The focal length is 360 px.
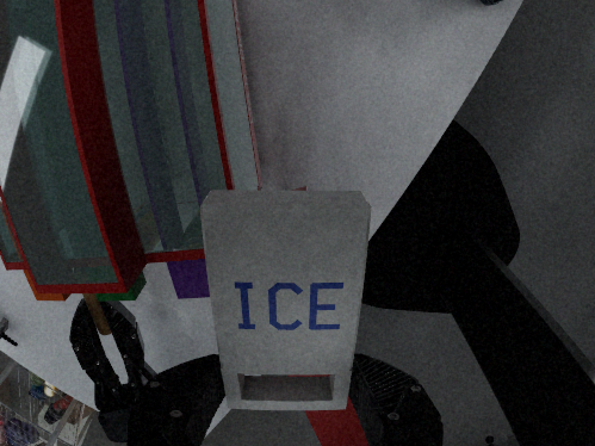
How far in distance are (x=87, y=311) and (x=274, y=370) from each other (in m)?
0.241

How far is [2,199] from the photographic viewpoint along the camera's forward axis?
186 millimetres

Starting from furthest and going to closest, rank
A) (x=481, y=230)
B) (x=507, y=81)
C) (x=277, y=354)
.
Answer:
(x=507, y=81) → (x=481, y=230) → (x=277, y=354)

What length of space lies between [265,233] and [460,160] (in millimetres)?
848

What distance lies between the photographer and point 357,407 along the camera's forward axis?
17.4cm

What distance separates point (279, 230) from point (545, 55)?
1.388m

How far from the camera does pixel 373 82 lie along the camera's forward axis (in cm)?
35.0

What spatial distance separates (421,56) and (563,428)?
0.532 m

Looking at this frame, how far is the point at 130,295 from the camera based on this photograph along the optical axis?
0.864 ft

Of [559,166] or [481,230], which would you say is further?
[559,166]

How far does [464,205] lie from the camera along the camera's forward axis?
0.903 m

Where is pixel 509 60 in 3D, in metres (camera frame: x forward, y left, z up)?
(1.006, -0.746, 0.554)

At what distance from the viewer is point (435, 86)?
1.150 ft

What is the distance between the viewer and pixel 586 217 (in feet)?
4.127

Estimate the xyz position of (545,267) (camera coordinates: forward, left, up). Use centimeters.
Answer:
(135.0, -112.2, -22.0)

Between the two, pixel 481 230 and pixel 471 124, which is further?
pixel 471 124

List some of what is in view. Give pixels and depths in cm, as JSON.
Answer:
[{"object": "light grey slab", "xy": [302, 242], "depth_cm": 14.8}]

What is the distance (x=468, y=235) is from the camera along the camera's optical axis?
0.827 m
